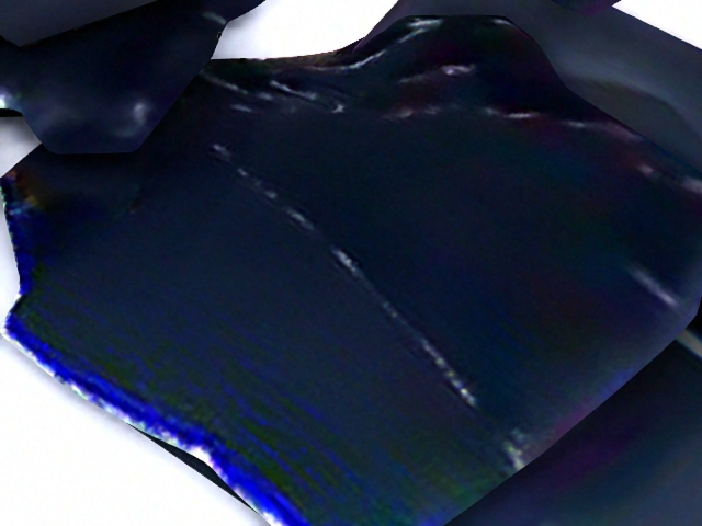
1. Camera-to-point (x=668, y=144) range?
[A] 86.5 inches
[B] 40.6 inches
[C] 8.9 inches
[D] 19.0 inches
D
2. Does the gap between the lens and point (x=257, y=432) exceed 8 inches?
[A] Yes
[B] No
A
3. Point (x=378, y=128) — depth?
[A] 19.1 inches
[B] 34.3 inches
A
